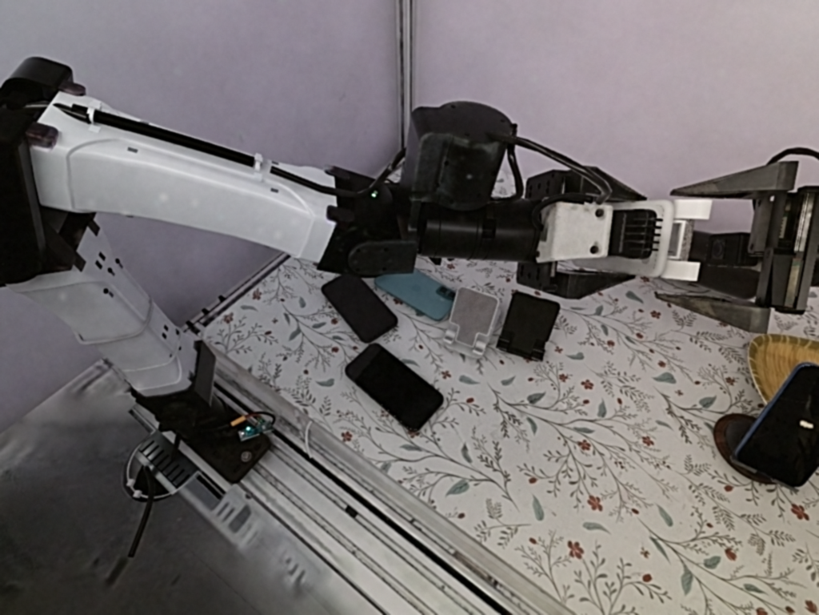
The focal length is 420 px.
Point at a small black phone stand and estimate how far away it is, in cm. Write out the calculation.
Location: (528, 339)
Edges: (505, 318), (551, 333)
Apparent size = √((551 − 505)² + (333 − 318)²) = 48 px
Real size ≈ 6.9 cm
Distance = focal length × real size / apparent size = 420 × 6.9 / 48 = 60.4 cm
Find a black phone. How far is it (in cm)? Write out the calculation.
Location: (409, 388)
Edges: (359, 354), (431, 417)
Apparent size = √((431 − 359)² + (417 − 354)²) = 96 px
Real size ≈ 14.8 cm
Distance = focal length × real size / apparent size = 420 × 14.8 / 96 = 64.8 cm
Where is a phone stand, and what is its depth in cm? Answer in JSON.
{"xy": [729, 427], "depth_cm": 57.6}
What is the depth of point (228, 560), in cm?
48.0
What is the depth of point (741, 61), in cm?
61.5
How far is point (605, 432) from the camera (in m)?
0.580
